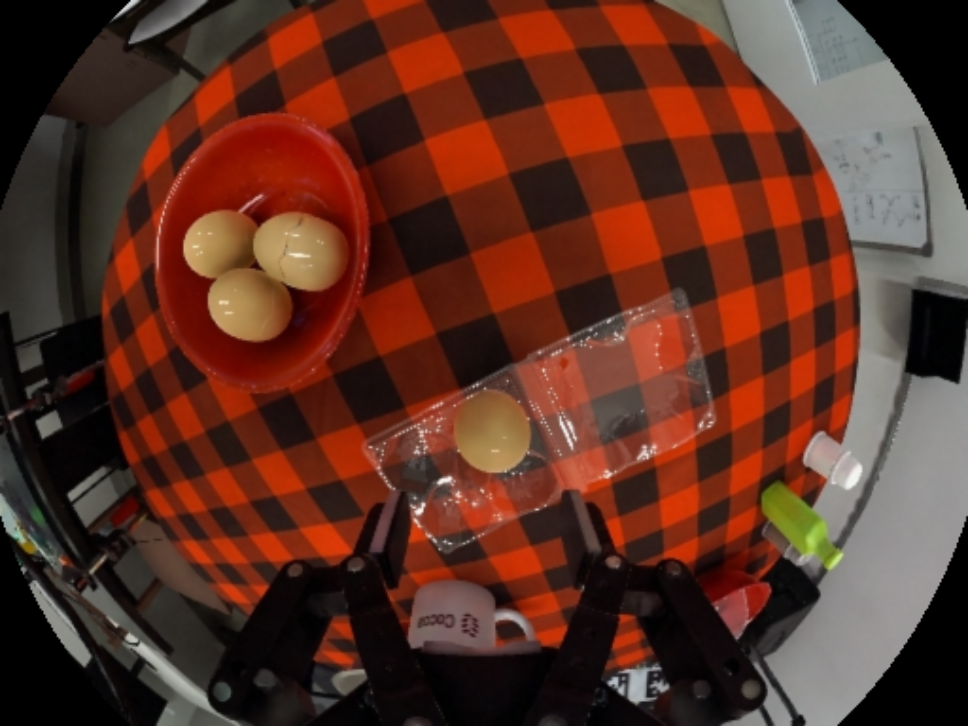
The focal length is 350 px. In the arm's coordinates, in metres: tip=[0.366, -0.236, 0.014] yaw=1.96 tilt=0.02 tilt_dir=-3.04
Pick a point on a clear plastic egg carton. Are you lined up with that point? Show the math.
Clear plastic egg carton: pixel (617, 401)
Going straight down, the gripper lands at: (483, 458)
Offset right in the image ≈ 0.097 m
Offset up in the image ≈ 0.004 m
Image right, in the arm's axes = (cos(yaw), sin(yaw)) = (cos(1.96), sin(1.96)) = (-0.379, 0.925)
Image up, in the arm's axes = (-sin(yaw), cos(yaw)) = (-0.925, -0.379)
Move = offset right × image right + offset up × image up = 0.097 × (-0.379, 0.925) + 0.004 × (-0.925, -0.379) = (-0.040, 0.088) m
Goal = tip + move = (0.366, -0.236) + (-0.040, 0.088) = (0.326, -0.148) m
Length of the move = √((-0.040)² + 0.088²) = 0.097 m
Lined up (within 0.02 m)? 0.097 ≥ 0.02, so no
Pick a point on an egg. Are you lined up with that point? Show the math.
Egg: pixel (496, 426)
Going straight down, the gripper lands at: (483, 458)
Offset right in the image ≈ 0.006 m
Offset up in the image ≈ 0.016 m
Image right, in the arm's axes = (cos(yaw), sin(yaw)) = (cos(1.96), sin(1.96)) = (-0.379, 0.925)
Image up, in the arm's axes = (-sin(yaw), cos(yaw)) = (-0.925, -0.379)
Move = offset right × image right + offset up × image up = 0.006 × (-0.379, 0.925) + 0.016 × (-0.925, -0.379) = (-0.017, -0.001) m
Goal = tip + move = (0.366, -0.236) + (-0.017, -0.001) = (0.349, -0.237) m
Length of the move = √((-0.017)² + (-0.001)²) = 0.017 m
Lined up (within 0.02 m)? 0.017 < 0.02, so yes
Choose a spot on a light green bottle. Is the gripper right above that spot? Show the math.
Light green bottle: pixel (802, 522)
Going straight down, the gripper lands at: (483, 458)
Offset right in the image ≈ 0.304 m
Offset up in the image ≈ -0.108 m
Image right, in the arm's axes = (cos(yaw), sin(yaw)) = (cos(1.96), sin(1.96)) = (-0.379, 0.925)
Image up, in the arm's axes = (-sin(yaw), cos(yaw)) = (-0.925, -0.379)
Move = offset right × image right + offset up × image up = 0.304 × (-0.379, 0.925) + (-0.108) × (-0.925, -0.379) = (-0.015, 0.322) m
Goal = tip + move = (0.366, -0.236) + (-0.015, 0.322) = (0.351, 0.086) m
Length of the move = √((-0.015)² + 0.322²) = 0.322 m
Lined up (within 0.02 m)? 0.322 ≥ 0.02, so no
